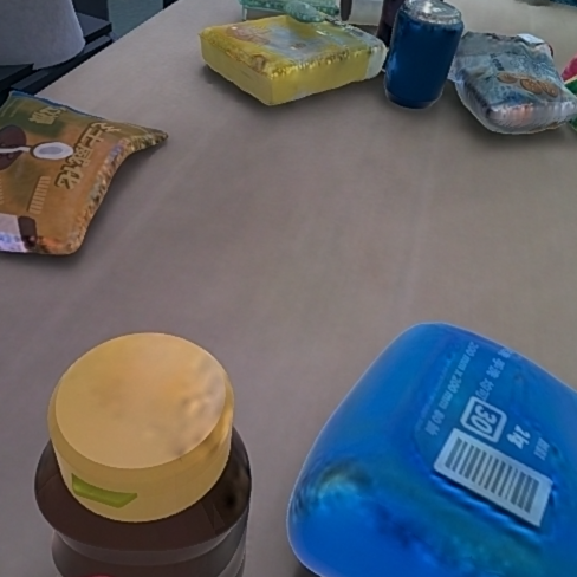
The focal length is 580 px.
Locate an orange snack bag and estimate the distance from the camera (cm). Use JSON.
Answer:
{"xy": [19, 203], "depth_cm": 35.5}

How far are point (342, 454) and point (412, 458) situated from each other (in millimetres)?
23

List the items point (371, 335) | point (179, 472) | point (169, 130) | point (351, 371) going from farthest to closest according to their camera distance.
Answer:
point (169, 130) → point (371, 335) → point (351, 371) → point (179, 472)

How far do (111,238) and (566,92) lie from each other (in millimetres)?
446

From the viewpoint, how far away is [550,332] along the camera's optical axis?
364 mm

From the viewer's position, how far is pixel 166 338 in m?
0.14

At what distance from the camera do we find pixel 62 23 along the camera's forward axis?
0.52 m

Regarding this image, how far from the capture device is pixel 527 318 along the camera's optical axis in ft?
1.22

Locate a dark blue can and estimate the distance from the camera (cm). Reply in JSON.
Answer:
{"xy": [421, 27], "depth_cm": 50.9}

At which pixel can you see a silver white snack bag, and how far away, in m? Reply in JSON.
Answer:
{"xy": [519, 66], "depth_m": 0.561}

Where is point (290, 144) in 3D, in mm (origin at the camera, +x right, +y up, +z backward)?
(2, 120, -486)

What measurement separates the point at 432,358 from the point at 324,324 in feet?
0.40

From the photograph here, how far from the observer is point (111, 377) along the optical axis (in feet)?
0.43

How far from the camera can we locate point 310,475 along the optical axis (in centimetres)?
20.5

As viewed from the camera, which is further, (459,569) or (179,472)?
(459,569)

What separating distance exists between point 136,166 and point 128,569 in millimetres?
336

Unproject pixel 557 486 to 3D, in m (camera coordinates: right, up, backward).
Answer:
(0.090, -0.066, -0.193)

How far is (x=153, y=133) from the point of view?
17.76 inches

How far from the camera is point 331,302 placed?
35.7 centimetres

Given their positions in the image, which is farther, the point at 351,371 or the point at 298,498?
the point at 351,371

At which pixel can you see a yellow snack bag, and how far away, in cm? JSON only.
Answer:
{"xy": [319, 59], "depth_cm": 52.8}
